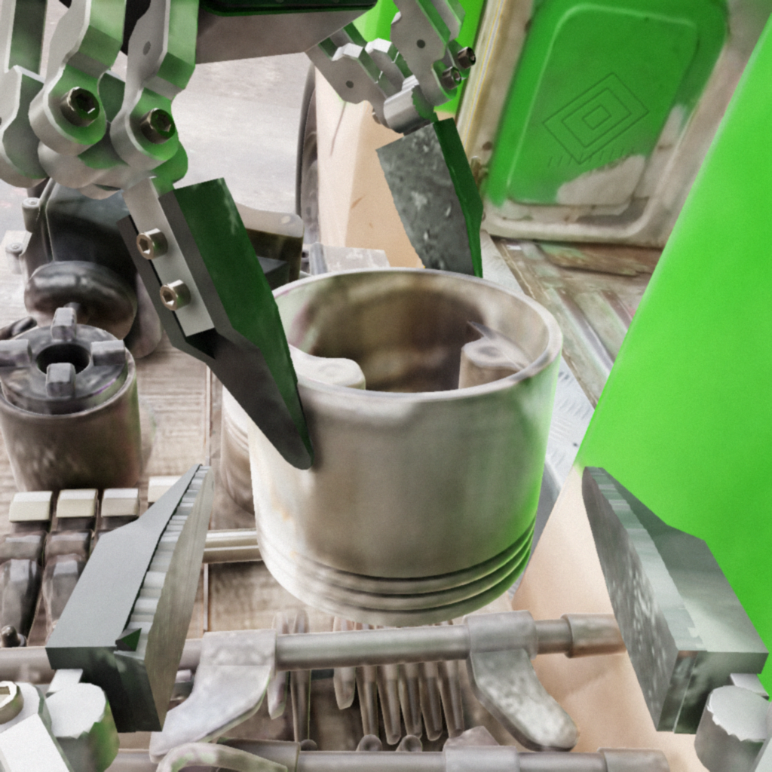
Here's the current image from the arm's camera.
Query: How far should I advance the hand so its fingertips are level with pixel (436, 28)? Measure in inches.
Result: Measured along the approach axis, the fingertips are short of pixel (436, 28) by 2.2 inches.
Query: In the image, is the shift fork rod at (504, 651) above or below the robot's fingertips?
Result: The shift fork rod at (504, 651) appears below the robot's fingertips in the image.
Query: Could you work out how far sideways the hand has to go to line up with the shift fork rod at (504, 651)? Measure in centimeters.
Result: The lateral shift required before the jaws line up with the shift fork rod at (504, 651) is 4.4 centimeters right.
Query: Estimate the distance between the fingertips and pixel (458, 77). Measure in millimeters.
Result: From the fingertips, the distance to pixel (458, 77) comes to 103 millimeters.
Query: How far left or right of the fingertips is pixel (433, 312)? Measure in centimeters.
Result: The side-to-side move that centers the gripper on pixel (433, 312) is 1.0 centimeters right.
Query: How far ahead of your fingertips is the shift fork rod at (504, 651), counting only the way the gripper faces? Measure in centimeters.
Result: Ignoring sideways offset, the shift fork rod at (504, 651) is ahead of the fingertips along the gripper's axis by 5.2 centimeters.
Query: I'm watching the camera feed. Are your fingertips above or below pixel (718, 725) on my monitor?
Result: In the 2D image, the fingertips are above pixel (718, 725).
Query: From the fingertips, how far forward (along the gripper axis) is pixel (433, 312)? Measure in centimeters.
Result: Along where the gripper points, the separation between its tips and pixel (433, 312) is 4.7 centimeters.
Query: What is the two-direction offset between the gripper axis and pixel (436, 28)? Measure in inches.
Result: The in-plane displacement from the gripper axis to pixel (436, 28) amounts to 0.4 inches right and 3.6 inches up.
